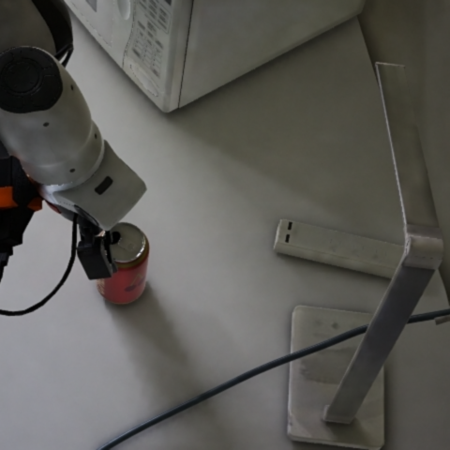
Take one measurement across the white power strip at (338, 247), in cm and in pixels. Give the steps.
Real size: about 4.5 cm
Endpoints: (335, 265), (342, 232)
Size in pixels = sqrt((342 - 335)^2 + (265 - 232)^2) = 34 px
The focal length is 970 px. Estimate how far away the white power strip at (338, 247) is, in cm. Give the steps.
Distance from the camera = focal length * real size / size in pixels = 970 * 4.5 / 34 = 128.4 cm
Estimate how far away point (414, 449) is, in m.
1.207
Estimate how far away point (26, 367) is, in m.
1.231
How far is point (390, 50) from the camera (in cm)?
144.3
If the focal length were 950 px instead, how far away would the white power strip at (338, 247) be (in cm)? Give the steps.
Distance from the camera = focal length * real size / size in pixels = 950 * 4.5 / 34 = 125.7 cm
